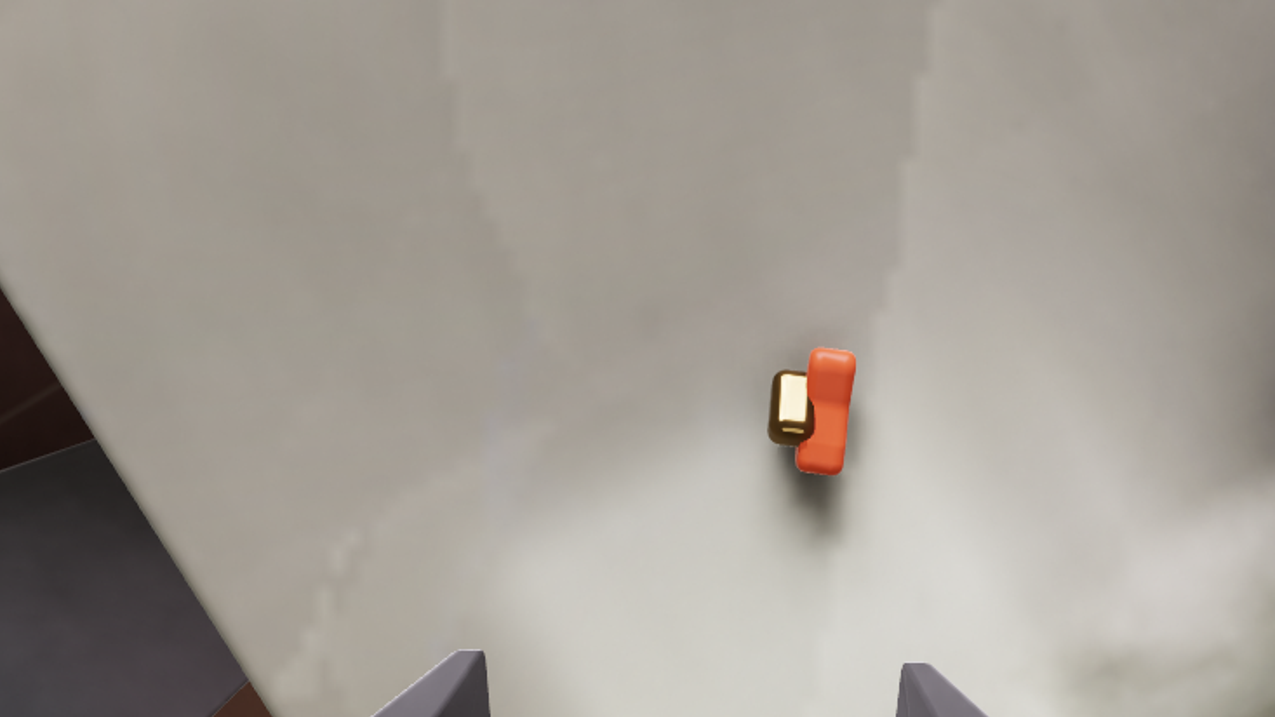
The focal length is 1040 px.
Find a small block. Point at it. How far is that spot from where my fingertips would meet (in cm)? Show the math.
Where the fingertips would meet: pixel (691, 702), depth ≈ 11.2 cm
Small block: pixel (806, 415), depth ≈ 18.8 cm
Forward = object depth − fingertip depth = 18.8 − 11.2 = 7.6 cm
Right of the fingertips ≈ 2.1 cm
Down from the fingertips ≈ -2.5 cm
Total distance = √(forward² + right² + down²) = √(7.6² + 2.1² + (-2.5)²) = 8.3 cm
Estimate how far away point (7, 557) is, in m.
0.683
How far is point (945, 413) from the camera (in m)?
0.198
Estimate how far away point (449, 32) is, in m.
0.195
